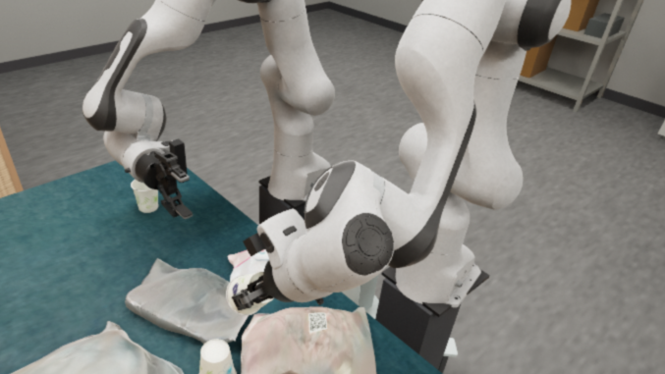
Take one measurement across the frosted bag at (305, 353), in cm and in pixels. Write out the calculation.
True size ≈ 26.7 cm
Edge pixels: (240, 357), (373, 349)
Size in the image = √((373 - 240)² + (357 - 349)²) = 133 px
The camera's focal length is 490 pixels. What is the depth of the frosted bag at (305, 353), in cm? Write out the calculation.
Depth = focal length · true size / size in the image = 490 · 26.7 / 133 = 98.4 cm
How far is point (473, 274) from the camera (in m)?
1.19
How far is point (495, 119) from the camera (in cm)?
87.4
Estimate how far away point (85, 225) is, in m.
1.30
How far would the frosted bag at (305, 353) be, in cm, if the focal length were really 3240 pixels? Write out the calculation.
Depth = focal length · true size / size in the image = 3240 · 26.7 / 133 = 650.4 cm
